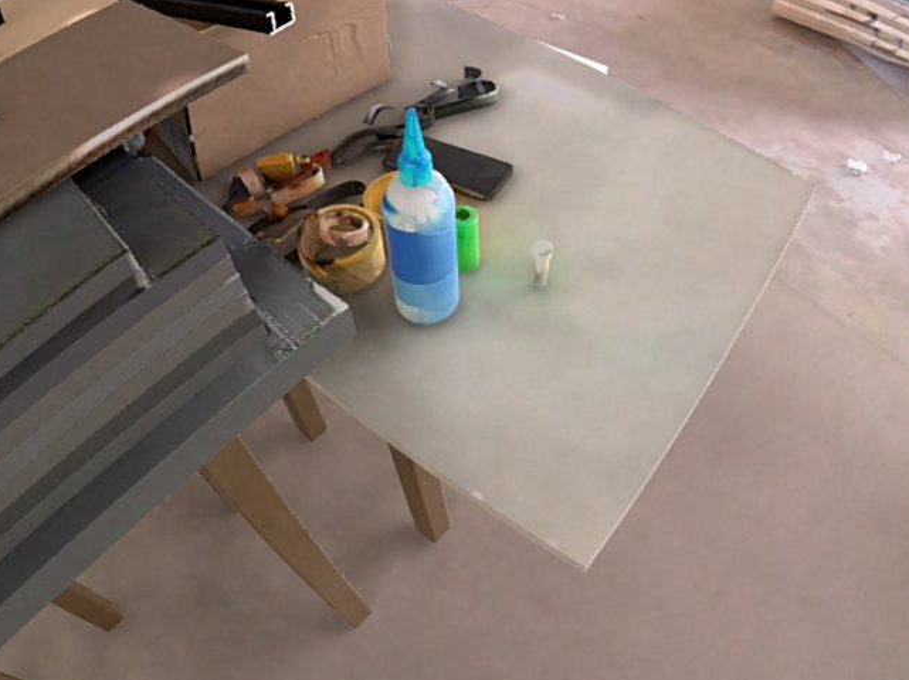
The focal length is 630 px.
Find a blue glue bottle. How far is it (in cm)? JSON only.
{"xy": [417, 255], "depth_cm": 51.0}
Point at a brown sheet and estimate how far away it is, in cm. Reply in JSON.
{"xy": [50, 98], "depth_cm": 42.4}
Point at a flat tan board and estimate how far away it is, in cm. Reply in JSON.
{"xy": [27, 12], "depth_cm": 59.5}
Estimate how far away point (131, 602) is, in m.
0.921
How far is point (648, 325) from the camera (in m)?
0.587
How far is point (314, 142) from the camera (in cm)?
78.0
